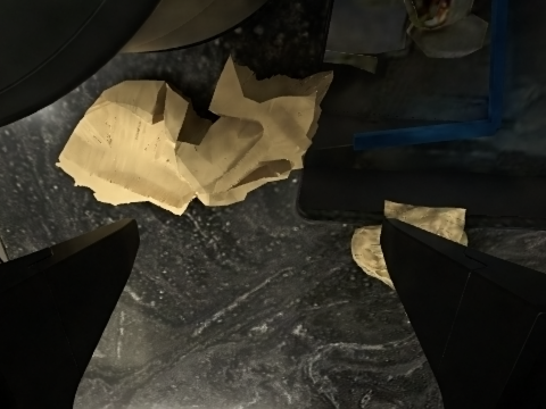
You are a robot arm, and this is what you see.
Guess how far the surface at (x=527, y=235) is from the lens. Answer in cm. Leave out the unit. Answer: 28.8
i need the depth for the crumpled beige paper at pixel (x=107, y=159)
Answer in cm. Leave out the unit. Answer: 22.0
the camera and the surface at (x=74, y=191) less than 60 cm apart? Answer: Yes.
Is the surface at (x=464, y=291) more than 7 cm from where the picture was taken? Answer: Yes.
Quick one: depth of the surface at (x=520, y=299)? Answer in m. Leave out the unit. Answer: 0.081
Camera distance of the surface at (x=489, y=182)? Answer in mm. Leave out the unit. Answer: 560
